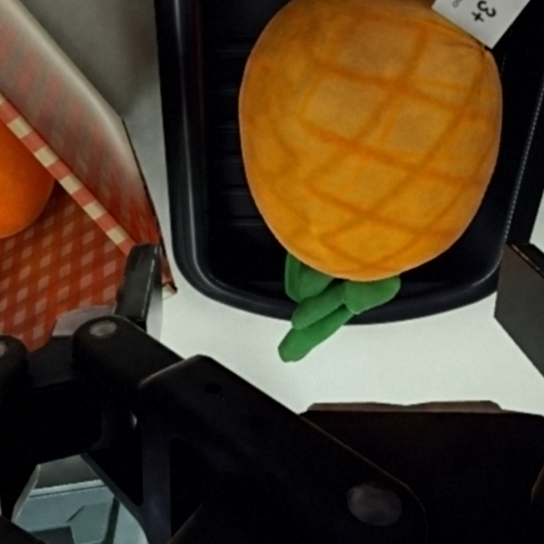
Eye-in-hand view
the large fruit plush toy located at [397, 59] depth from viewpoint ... 16.8 cm.
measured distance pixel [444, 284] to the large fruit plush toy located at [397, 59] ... 15.1 cm.
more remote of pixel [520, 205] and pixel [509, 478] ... Pixel [520, 205].
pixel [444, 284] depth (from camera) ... 29.9 cm.
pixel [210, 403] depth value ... 9.1 cm.
